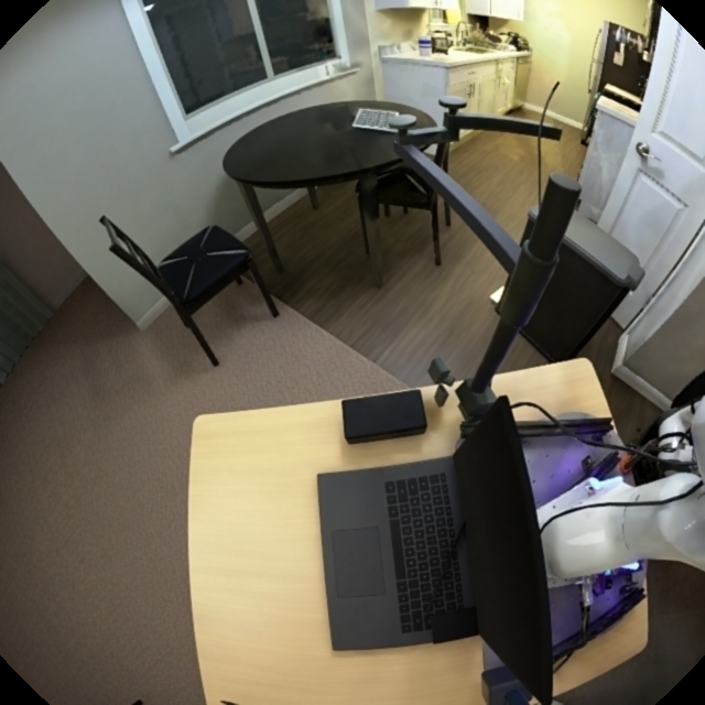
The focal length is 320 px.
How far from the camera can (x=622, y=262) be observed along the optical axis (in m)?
0.827

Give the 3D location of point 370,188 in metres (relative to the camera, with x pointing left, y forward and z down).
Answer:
(-0.072, 1.160, -0.651)

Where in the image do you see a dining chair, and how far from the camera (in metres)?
(217, 250), 1.328 metres

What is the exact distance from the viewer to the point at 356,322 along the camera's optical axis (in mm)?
1615

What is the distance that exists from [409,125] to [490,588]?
0.639 metres

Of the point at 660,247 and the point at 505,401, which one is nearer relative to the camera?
the point at 505,401

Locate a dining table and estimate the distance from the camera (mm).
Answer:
(351, 154), 1116 mm

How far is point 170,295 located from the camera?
114.1cm

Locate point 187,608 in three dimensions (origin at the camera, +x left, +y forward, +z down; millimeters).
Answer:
(734, 968, 1142)

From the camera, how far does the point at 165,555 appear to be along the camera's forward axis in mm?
1101

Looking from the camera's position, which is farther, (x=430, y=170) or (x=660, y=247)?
(x=660, y=247)

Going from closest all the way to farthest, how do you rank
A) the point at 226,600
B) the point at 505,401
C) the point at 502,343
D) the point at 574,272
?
the point at 505,401
the point at 502,343
the point at 226,600
the point at 574,272

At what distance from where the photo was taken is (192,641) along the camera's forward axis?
880 millimetres

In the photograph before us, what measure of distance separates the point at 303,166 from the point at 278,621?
1.397 m

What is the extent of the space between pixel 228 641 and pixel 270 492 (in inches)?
12.87

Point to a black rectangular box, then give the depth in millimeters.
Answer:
(380, 415), 546 millimeters

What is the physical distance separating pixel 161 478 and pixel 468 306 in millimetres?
1791

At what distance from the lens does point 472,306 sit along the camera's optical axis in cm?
157.6

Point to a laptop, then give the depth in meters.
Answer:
(399, 523), 0.473 meters

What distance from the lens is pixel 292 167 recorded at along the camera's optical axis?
44.06 inches

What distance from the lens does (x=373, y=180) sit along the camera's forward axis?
3.748 feet
